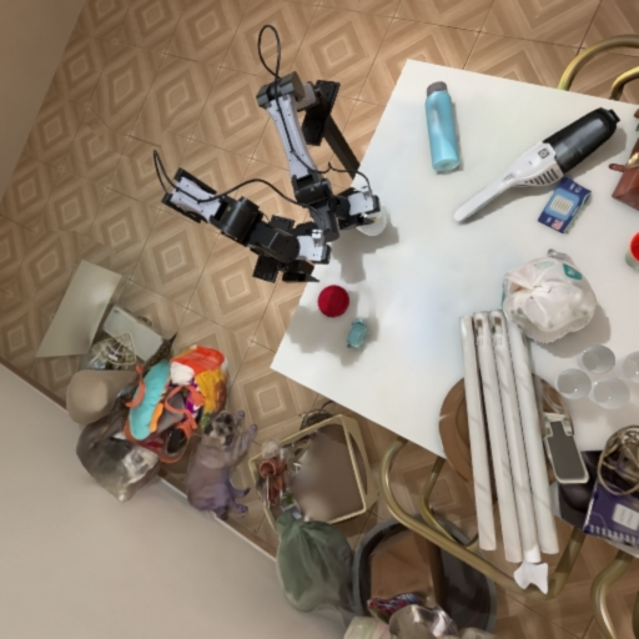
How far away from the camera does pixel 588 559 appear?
1698mm

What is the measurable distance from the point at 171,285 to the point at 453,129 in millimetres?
1743

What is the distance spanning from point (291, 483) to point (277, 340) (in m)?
0.676

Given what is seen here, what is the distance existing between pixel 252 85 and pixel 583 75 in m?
1.585

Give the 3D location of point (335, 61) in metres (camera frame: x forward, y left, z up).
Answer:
(2.323, -0.079, 1.303)

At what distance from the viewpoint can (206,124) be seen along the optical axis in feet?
8.383

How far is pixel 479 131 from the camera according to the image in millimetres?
1287

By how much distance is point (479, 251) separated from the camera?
49.08 inches

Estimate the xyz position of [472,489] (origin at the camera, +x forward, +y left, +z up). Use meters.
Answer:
(1.862, -0.620, -0.690)

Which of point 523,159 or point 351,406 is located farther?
point 351,406

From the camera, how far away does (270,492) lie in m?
1.891

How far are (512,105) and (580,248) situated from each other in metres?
0.444

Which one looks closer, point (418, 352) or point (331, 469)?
point (418, 352)

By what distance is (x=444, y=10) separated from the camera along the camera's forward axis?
7.067ft

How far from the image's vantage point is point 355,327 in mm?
1280

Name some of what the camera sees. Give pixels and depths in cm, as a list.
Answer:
- long white marbled tubes (491, 544): 109.0 cm
- white marbled paper roll (521, 468): 109.0 cm
- round brown tray (453, 412): 119.7 cm

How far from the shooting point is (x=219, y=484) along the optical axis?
215.3cm

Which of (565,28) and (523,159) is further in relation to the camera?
(565,28)
